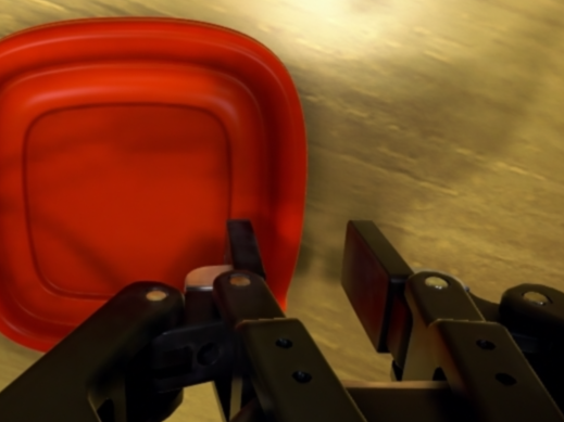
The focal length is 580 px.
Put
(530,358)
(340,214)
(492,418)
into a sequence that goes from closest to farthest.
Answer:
(492,418) → (530,358) → (340,214)

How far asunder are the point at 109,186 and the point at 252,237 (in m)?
0.054

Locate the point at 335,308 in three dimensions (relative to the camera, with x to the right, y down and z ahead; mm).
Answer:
(18, 35, 212)

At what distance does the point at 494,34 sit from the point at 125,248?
0.431 ft

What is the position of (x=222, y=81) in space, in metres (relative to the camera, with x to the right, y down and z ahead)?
(-0.018, -0.039, 0.172)

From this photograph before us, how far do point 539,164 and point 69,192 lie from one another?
0.152 meters

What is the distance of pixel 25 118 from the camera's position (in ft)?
0.532

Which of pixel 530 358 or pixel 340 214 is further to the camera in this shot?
pixel 340 214

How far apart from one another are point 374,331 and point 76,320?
10.3 cm

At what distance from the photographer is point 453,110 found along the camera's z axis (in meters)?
0.193

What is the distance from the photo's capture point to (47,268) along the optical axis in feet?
0.596

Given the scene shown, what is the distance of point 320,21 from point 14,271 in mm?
125

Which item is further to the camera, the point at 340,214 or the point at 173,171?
the point at 340,214

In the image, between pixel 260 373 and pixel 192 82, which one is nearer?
pixel 260 373

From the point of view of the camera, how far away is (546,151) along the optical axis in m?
0.203

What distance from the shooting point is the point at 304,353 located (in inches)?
3.74

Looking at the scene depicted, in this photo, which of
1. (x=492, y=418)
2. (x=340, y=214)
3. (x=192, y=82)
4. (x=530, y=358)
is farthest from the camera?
(x=340, y=214)

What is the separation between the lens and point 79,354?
0.095 m

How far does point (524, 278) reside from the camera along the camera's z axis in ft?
0.721

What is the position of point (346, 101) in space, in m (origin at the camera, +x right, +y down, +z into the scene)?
(0.019, -0.034, 0.186)

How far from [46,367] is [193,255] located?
10.1cm

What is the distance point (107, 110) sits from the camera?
168 mm

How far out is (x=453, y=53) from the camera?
0.186 m
